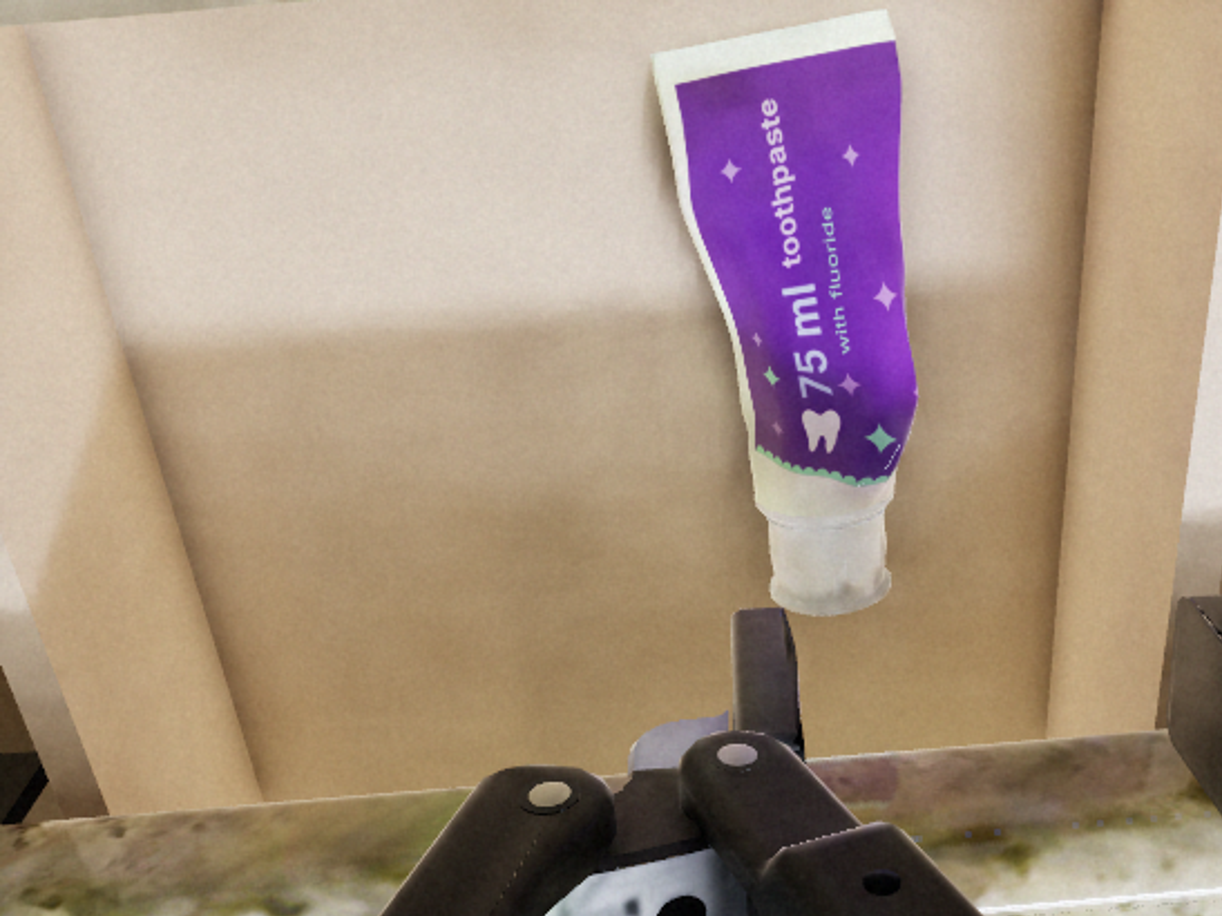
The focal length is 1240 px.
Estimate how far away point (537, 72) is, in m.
0.273
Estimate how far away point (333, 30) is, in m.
0.267
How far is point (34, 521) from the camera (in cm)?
25.3
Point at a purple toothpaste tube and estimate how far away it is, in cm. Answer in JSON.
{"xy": [785, 112], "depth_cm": 27.0}
